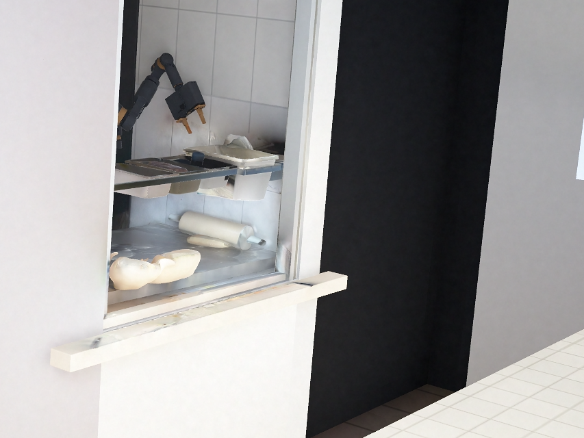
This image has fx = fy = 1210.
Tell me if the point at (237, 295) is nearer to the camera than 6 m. Yes
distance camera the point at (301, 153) Approximately 4.10 m
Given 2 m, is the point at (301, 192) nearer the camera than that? No
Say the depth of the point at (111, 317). Approximately 3.49 m
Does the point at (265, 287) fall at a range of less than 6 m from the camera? Yes
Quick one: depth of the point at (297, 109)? Approximately 4.08 m
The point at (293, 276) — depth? Approximately 4.20 m
